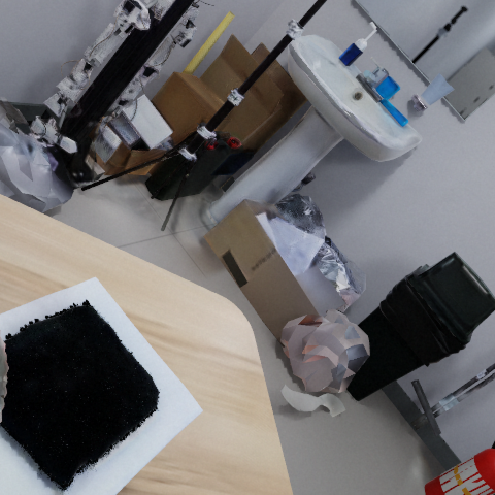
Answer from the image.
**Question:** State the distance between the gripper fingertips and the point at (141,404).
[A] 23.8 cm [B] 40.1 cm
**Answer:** [A] 23.8 cm

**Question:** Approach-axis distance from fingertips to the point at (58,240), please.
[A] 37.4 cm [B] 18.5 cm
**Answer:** [A] 37.4 cm

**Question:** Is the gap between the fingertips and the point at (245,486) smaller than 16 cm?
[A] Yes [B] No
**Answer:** [B] No

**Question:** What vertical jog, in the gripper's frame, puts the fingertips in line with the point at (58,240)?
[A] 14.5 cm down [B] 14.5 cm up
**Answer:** [A] 14.5 cm down

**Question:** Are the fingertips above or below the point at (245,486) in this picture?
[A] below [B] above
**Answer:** [B] above

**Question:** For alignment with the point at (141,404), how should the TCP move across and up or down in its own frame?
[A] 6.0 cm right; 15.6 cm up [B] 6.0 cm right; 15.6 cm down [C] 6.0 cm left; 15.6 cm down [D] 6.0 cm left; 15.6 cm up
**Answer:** [C] 6.0 cm left; 15.6 cm down

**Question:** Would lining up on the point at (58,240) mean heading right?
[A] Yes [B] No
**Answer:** [B] No

